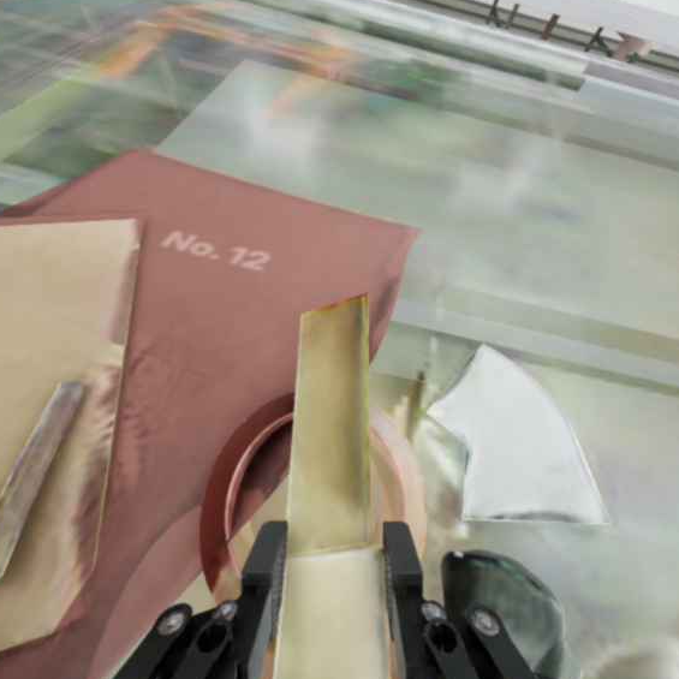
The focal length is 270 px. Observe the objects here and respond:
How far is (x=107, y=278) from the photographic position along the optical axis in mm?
205

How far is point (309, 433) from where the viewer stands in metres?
0.10

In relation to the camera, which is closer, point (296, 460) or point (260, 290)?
point (296, 460)

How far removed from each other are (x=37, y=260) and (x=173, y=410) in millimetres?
162

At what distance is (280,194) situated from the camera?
0.890ft

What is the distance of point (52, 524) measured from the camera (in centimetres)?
14.2

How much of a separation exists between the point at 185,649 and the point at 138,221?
0.28m

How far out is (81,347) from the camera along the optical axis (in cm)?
18.1

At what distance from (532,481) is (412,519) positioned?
10.9 centimetres

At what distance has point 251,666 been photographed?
0.187 ft

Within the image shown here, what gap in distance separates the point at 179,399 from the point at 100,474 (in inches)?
1.96

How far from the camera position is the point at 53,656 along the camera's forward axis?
12.3 cm

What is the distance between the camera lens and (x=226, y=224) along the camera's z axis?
245 millimetres

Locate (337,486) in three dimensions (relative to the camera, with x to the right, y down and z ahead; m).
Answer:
(-0.001, 0.049, 0.092)

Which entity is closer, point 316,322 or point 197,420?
point 316,322

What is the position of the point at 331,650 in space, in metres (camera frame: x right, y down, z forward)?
(-0.002, 0.084, 0.076)

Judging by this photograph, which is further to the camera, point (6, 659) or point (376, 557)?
point (6, 659)
